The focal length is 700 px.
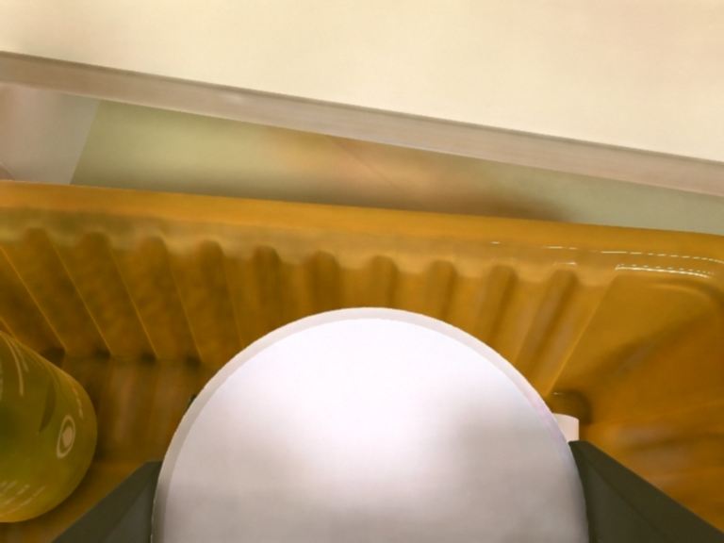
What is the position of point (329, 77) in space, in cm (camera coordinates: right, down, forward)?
(-0.7, -4.2, 15.2)

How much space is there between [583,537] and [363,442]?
33 mm

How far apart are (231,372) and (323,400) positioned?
15 millimetres

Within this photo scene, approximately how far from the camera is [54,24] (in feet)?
0.518

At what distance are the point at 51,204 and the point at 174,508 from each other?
4.08 inches

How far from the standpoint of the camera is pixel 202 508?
0.323 feet

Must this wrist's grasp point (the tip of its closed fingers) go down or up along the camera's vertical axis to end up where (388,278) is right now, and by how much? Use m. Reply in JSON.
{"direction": "up", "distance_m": 0.031}

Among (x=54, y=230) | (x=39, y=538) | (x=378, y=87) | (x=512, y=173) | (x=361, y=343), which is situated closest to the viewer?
(x=361, y=343)

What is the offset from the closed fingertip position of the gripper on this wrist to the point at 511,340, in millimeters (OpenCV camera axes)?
(41, -14, 85)

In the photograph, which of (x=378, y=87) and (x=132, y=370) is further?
(x=132, y=370)

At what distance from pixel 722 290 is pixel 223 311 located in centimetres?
13.1

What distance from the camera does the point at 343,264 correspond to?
174 mm

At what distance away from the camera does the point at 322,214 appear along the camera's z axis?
0.570ft

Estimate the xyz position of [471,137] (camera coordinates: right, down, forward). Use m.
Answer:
(0.024, -0.029, 0.151)

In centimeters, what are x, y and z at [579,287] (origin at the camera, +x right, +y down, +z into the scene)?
(5.4, 0.4, 17.3)

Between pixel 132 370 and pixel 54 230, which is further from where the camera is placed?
pixel 132 370

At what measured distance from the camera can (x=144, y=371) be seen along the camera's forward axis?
0.738 ft

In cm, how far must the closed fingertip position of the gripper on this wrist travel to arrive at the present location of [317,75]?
8.7

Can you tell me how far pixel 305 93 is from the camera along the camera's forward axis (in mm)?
151

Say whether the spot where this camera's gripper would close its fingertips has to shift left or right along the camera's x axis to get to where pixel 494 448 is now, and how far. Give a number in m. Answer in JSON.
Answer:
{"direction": "right", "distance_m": 0.018}

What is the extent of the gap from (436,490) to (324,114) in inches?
3.44

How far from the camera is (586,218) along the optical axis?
0.250 metres

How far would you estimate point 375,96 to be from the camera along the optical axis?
0.150m

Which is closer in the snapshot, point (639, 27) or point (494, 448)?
point (494, 448)

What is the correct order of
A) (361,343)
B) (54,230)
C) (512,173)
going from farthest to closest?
(512,173)
(54,230)
(361,343)

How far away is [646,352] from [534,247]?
0.053 metres

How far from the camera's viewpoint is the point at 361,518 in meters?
0.098
